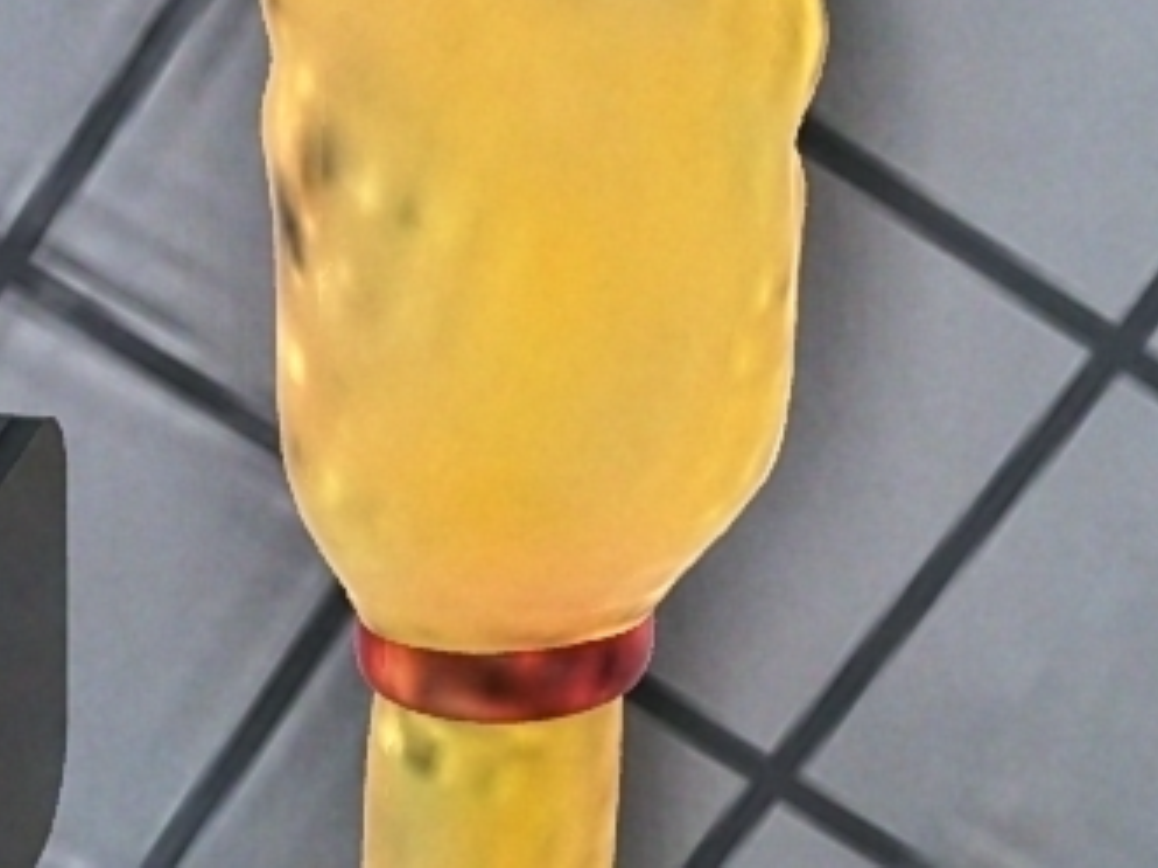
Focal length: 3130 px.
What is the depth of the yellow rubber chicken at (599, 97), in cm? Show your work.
Actual size ≈ 4.0 cm
Edge pixels: (262, 108), (814, 90)
Size in pixels = √((814 - 262)² + (108 - 90)²) = 552 px
Distance = focal length × actual size / size in pixels = 3130 × 4.0 / 552 = 22.7 cm
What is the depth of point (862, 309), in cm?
25.2
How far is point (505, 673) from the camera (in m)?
0.24
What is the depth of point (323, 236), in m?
0.22
